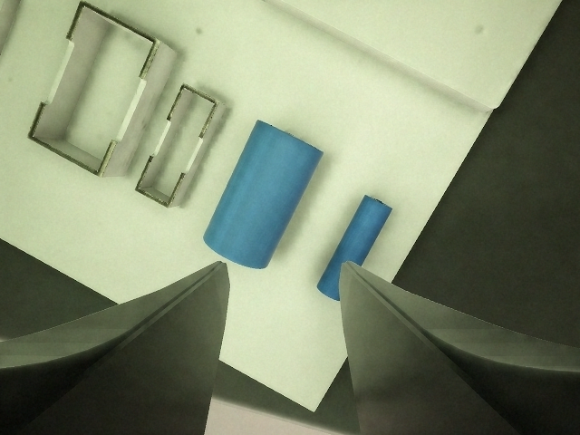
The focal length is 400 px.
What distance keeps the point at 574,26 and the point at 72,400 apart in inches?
8.96

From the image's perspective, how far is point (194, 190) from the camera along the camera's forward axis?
0.201 metres

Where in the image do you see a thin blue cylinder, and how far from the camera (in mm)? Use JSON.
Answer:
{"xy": [352, 236], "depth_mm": 182}

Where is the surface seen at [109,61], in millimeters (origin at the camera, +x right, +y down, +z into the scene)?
(-88, -76, 197)

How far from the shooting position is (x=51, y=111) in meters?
0.188

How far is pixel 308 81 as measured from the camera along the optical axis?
7.41 inches

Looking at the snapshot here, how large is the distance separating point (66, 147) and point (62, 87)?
28 mm

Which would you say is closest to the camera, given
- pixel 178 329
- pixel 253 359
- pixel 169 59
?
pixel 178 329

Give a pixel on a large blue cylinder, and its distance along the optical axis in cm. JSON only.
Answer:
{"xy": [236, 221], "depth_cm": 16.7}

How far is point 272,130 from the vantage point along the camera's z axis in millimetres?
162

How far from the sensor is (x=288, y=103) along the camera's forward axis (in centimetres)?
19.0

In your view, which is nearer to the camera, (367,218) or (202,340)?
(202,340)

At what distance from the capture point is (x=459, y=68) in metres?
0.168

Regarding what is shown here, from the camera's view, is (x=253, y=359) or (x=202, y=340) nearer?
(x=202, y=340)

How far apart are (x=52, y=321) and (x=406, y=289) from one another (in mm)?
191

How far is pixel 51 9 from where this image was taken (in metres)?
0.197

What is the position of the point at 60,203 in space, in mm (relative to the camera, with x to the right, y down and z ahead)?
(-119, -7, 209)

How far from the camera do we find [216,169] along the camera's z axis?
198 millimetres

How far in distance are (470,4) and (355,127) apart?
0.217 feet
